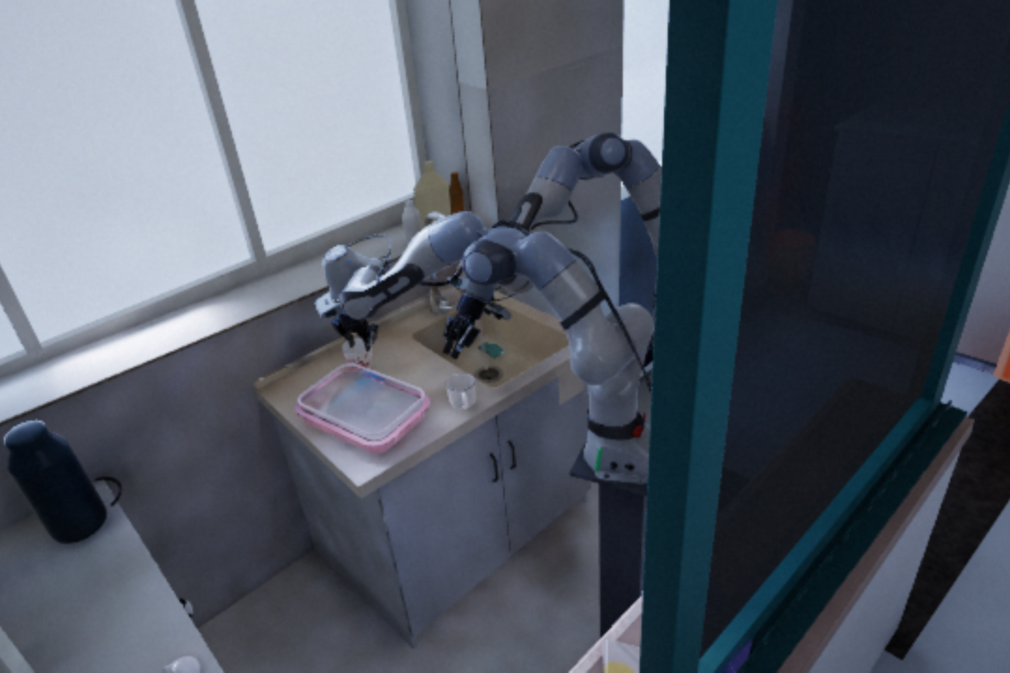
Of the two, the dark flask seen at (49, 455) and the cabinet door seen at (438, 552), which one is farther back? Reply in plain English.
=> The cabinet door is further.
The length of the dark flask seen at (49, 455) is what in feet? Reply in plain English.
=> It's about 1.0 ft long.
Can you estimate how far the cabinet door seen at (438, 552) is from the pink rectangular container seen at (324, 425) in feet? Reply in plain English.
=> Somewhere around 1.7 ft.
